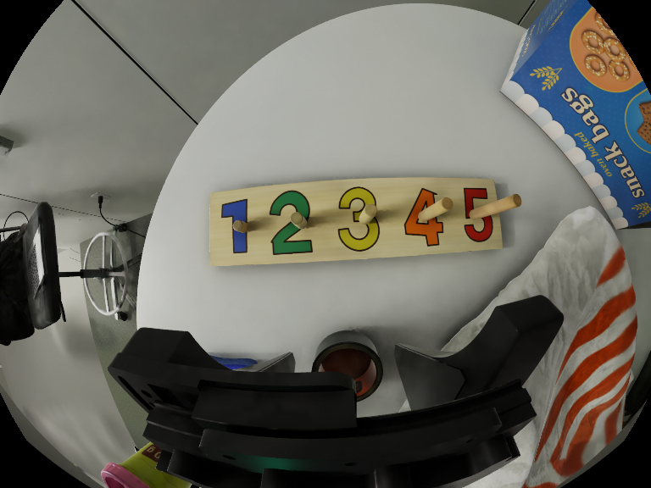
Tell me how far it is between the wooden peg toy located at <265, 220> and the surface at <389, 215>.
About 83 mm.
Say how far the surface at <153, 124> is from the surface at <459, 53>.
About 804 mm.
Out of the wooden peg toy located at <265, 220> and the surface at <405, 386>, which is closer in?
The surface at <405, 386>.
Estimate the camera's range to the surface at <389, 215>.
About 159 mm.
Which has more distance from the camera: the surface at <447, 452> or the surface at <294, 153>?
The surface at <294, 153>.
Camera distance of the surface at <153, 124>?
About 576 mm.
